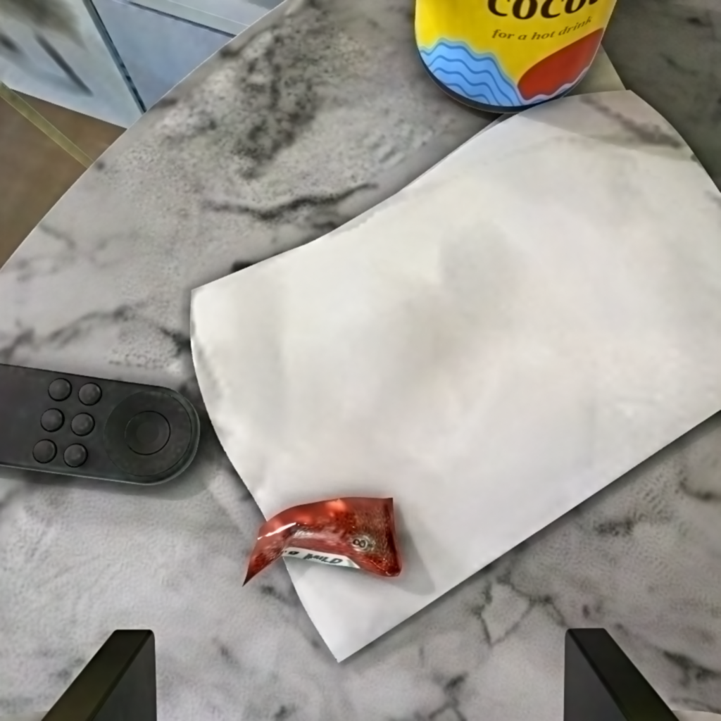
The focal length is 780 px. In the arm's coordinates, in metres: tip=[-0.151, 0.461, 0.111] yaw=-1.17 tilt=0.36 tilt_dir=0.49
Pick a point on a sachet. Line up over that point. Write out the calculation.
Sachet: pixel (338, 521)
Going straight down, the gripper lands at: (373, 632)
Error right in the image ≈ -0.010 m
Error up in the image ≈ 0.037 m
Image right, in the arm's axes = (cos(yaw), sin(yaw)) = (cos(-1.17), sin(-1.17)) = (0.390, -0.921)
Image up, in the arm's axes = (-sin(yaw), cos(yaw)) = (0.921, 0.390)
Move = error right × image right + error up × image up = -0.010 × (0.390, -0.921) + 0.037 × (0.921, 0.390) = (0.030, 0.024) m
Target = tip + move = (-0.151, 0.461) + (0.030, 0.024) = (-0.121, 0.485) m
Distance to move = √(0.030² + 0.024²) = 0.038 m
Lined up before moving (within 0.02 m)? 0.038 ≥ 0.02, so no
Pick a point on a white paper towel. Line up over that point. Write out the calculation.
White paper towel: pixel (444, 392)
Going straight down, the gripper lands at: (373, 632)
Error right in the image ≈ 0.029 m
Error up in the image ≈ 0.089 m
Image right, in the arm's axes = (cos(yaw), sin(yaw)) = (cos(-1.17), sin(-1.17)) = (0.390, -0.921)
Image up, in the arm's axes = (-sin(yaw), cos(yaw)) = (0.921, 0.390)
Move = error right × image right + error up × image up = 0.029 × (0.390, -0.921) + 0.089 × (0.921, 0.390) = (0.093, 0.008) m
Target = tip + move = (-0.151, 0.461) + (0.093, 0.008) = (-0.058, 0.469) m
Distance to move = √(0.093² + 0.008²) = 0.093 m
Lined up before moving (within 0.02 m)? 0.093 ≥ 0.02, so no
